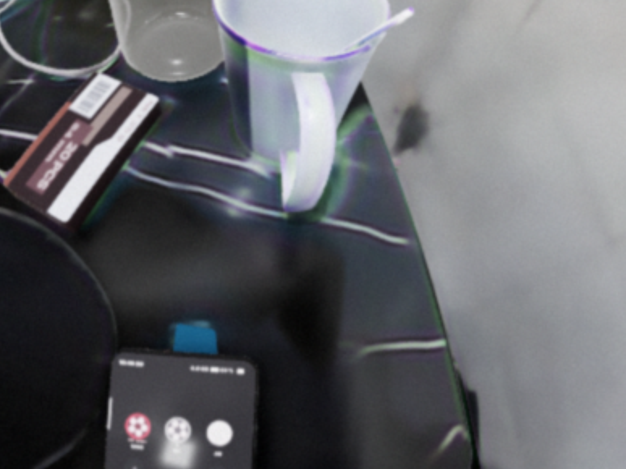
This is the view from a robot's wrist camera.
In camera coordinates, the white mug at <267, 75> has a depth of 0.19 m.
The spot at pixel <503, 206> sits 0.68 m from the camera.
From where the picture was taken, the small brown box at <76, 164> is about 0.23 m away.
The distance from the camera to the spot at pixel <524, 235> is 0.64 m.
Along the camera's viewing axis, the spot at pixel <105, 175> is 0.24 m out.
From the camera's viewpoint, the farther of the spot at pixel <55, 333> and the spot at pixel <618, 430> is the spot at pixel <618, 430>.
